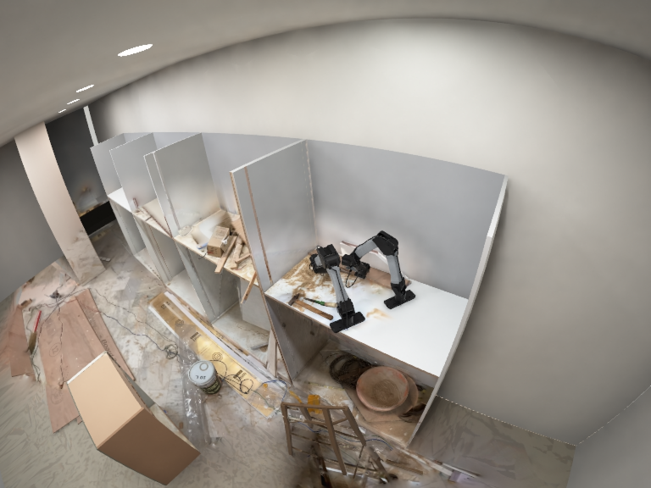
farther one between the large round container at column 384, row 396 and the surface at column 617, row 192 = the large round container at column 384, row 396
distance camera to the surface at column 214, row 85 = 2.1 meters
viewer distance to the brown stand at column 306, row 413 = 1.7 meters
